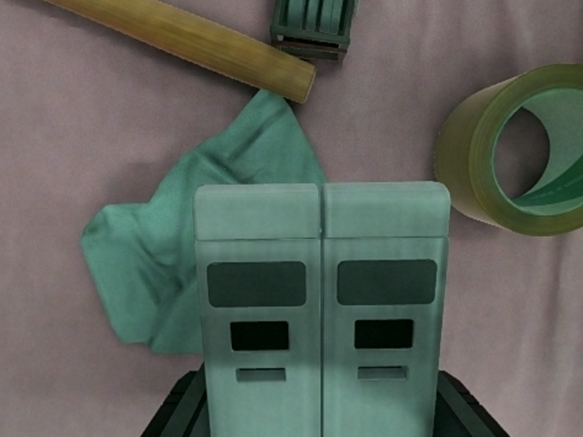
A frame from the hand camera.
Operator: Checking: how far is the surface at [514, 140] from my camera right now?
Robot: 21.4 centimeters
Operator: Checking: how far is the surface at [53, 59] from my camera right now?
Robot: 21.4 centimeters
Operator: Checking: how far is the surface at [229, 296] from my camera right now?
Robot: 6.9 centimeters
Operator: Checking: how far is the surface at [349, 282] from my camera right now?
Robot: 6.8 centimeters
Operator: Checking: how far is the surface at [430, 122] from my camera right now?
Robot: 21.4 centimeters
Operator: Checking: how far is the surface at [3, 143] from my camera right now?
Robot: 22.9 centimeters
